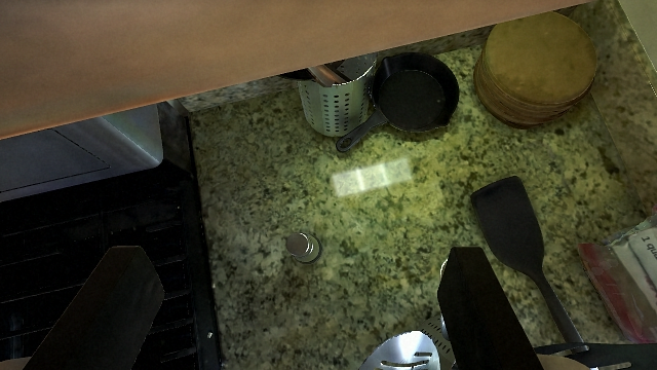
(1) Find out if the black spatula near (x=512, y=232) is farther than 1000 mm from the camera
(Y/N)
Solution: N
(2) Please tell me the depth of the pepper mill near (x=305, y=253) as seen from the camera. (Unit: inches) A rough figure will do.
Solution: The pepper mill near (x=305, y=253) sits about 16 in away.
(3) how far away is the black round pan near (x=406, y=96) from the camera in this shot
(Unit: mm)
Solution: 608 mm from the camera.
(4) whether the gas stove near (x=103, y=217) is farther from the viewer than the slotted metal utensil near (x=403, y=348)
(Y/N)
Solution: Y
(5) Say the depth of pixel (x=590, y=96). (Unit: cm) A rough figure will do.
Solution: 60 cm, roughly.
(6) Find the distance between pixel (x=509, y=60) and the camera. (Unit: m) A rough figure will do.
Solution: About 0.53 m from the camera.
